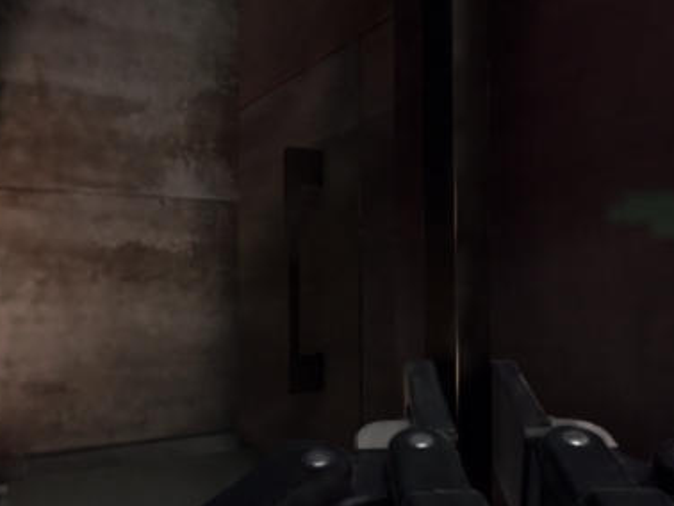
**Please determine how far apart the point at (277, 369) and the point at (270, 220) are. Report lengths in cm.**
Approximately 15.9 centimetres.

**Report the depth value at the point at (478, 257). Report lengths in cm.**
Close to 16.0 centimetres.

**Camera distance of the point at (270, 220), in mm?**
Roughly 746 millimetres.

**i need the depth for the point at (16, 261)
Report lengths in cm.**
About 80.0 centimetres.

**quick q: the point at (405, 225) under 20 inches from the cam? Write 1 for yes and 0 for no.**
1

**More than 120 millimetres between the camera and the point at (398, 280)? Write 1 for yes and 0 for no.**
1

